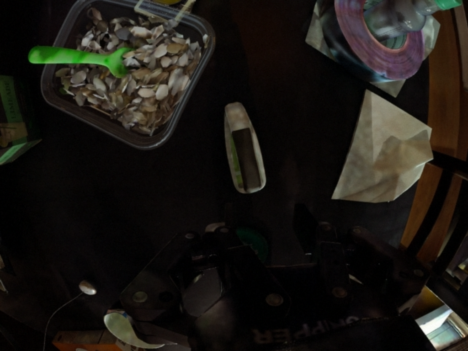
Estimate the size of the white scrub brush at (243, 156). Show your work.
True span: about 9.5 cm
Opposite edges: (232, 103), (252, 192)
Span in pixels = sqrt((252 - 232)^2 + (192 - 103)^2) = 91 px
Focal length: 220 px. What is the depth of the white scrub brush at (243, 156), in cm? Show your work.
Depth = focal length * true span / span in pixels = 220 * 9.5 / 91 = 23.0 cm
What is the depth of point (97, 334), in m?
0.36
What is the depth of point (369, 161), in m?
0.28
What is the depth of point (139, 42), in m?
0.20
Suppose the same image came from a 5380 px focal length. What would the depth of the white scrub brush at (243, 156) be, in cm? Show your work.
Depth = focal length * true span / span in pixels = 5380 * 9.5 / 91 = 561.6 cm
